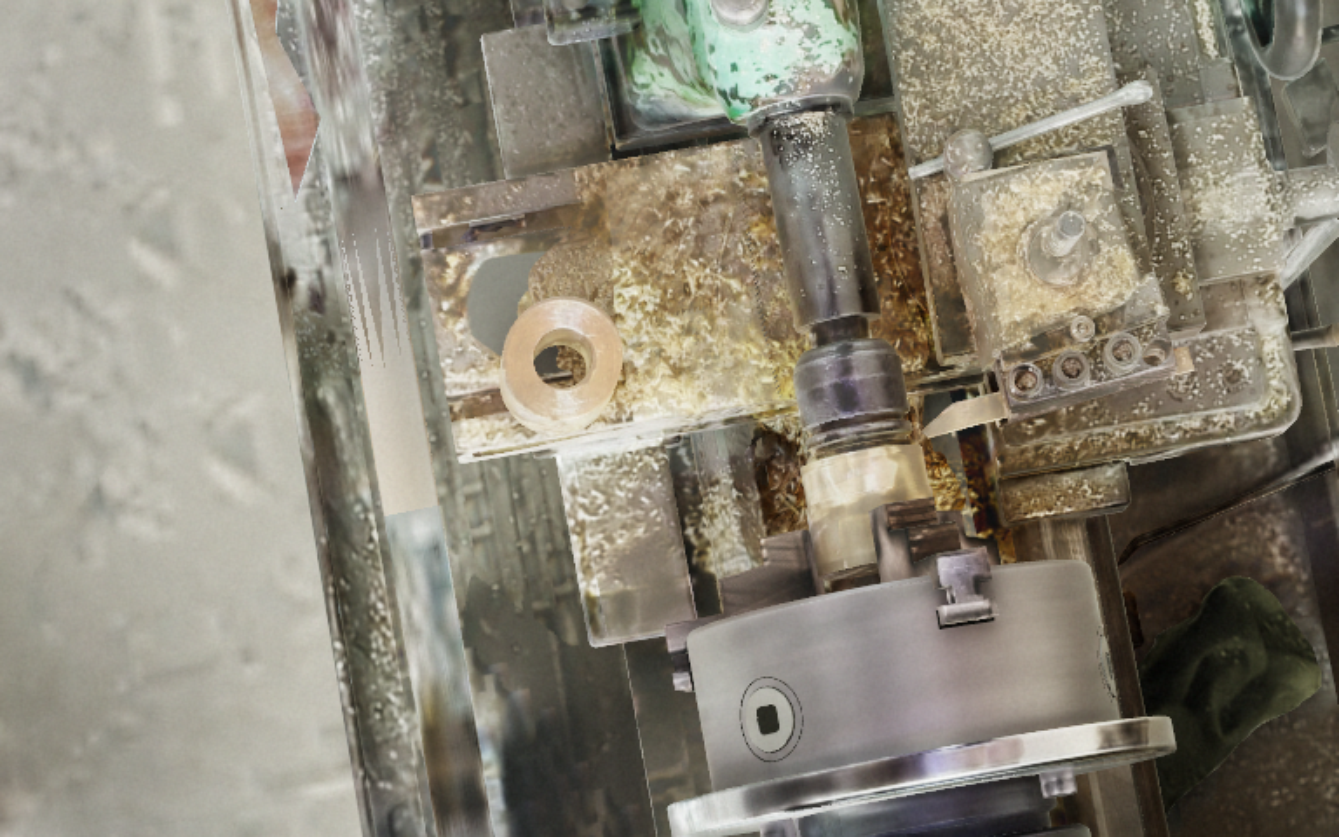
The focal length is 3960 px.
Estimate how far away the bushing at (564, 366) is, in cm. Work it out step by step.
Physical span ≈ 5.0 cm
Endpoints: (503, 346), (616, 384)
Span in pixels = √((616 − 503)² + (384 − 346)²) = 119 px
Distance from the camera = focal length × physical span / span in pixels = 3960 × 5.0 / 119 = 166.4 cm
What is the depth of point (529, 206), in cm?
173.4
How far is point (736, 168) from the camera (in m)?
1.74
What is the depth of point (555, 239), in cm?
173.2
